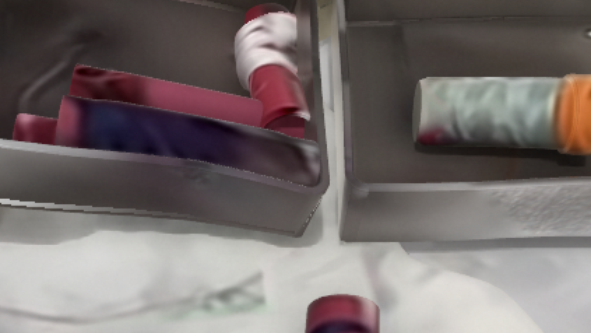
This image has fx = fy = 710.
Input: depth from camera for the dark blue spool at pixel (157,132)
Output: Roughly 0.139 m from the viewpoint.
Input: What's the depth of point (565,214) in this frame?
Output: 0.166 m, roughly.
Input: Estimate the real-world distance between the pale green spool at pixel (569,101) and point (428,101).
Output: It's about 0.033 m.
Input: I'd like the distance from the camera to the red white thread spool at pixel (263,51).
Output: The camera is 0.180 m from the red white thread spool at pixel (263,51).
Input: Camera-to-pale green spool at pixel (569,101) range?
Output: The depth is 0.175 m.
